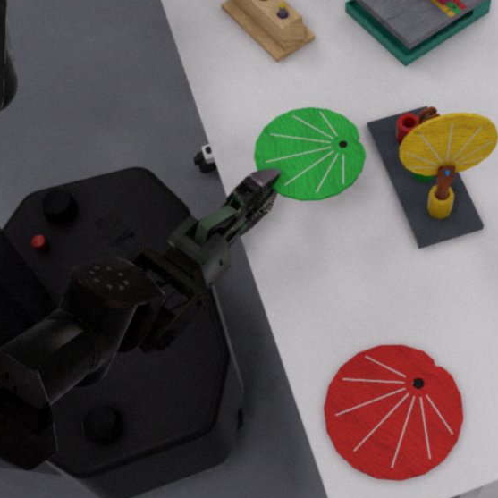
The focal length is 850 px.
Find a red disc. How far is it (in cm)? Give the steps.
Position in the image: (408, 417)
Edge pixels: (344, 363), (442, 461)
Apparent size = sqrt((442 - 344)^2 + (461 - 363)^2) = 139 px
Real size ≈ 17.2 cm
Depth = focal length * real size / apparent size = 850 * 17.2 / 139 = 105.2 cm
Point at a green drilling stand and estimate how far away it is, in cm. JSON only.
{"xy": [409, 11], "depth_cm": 131.1}
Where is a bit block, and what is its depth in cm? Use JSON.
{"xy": [265, 23], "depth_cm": 133.3}
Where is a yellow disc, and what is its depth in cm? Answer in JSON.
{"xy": [449, 144], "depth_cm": 106.1}
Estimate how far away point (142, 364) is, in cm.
157.7
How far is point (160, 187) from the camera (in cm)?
176.3
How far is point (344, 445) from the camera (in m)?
1.040
